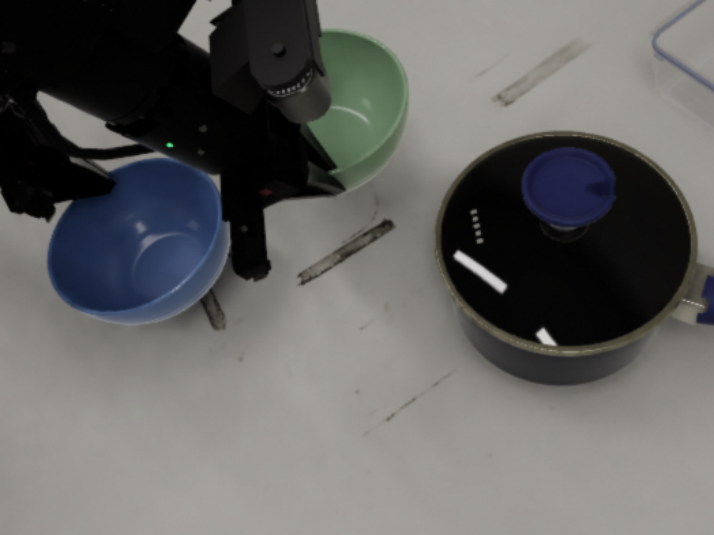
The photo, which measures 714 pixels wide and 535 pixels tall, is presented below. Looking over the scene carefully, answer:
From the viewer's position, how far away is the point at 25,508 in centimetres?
52.0

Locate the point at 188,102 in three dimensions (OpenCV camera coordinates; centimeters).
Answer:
(-7.9, -7.8, 33.8)

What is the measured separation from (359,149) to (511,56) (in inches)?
8.54

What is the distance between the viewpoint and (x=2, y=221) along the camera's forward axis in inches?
25.79

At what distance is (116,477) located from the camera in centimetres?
51.7

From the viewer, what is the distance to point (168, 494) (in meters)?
0.503

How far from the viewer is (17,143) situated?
0.482 m

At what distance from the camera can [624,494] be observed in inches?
17.38

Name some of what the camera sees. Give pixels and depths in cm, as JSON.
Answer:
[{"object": "blue bowl", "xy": [175, 214], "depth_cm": 58.1}, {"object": "glass pot lid", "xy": [536, 260], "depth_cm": 42.4}]

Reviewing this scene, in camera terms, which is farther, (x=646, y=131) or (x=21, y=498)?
(x=646, y=131)

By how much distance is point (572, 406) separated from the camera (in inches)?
18.71

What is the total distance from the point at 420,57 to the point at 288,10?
355mm

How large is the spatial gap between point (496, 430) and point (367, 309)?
5.37 inches

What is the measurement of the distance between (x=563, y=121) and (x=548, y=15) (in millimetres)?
131

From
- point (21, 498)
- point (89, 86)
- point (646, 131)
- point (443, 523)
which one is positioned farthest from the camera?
point (646, 131)

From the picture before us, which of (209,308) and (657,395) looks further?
(209,308)

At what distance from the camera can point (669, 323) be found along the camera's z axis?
0.489m

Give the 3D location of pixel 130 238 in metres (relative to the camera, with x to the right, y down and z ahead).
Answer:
(-0.181, -0.023, 0.581)
